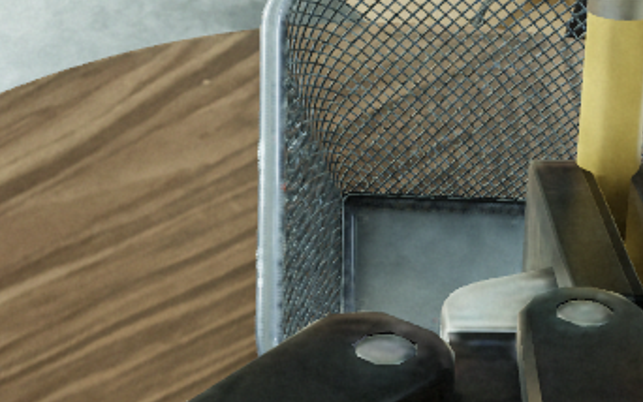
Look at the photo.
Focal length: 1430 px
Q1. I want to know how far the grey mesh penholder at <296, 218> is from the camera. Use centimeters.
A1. about 31.1 centimeters

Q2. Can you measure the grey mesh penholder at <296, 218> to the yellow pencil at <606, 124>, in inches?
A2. about 6.2 inches

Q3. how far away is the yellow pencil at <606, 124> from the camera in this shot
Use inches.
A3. about 6.3 inches

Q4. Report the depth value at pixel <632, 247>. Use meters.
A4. about 0.161 meters

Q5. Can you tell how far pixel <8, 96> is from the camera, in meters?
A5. about 0.402 meters

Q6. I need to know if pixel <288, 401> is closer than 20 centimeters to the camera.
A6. yep

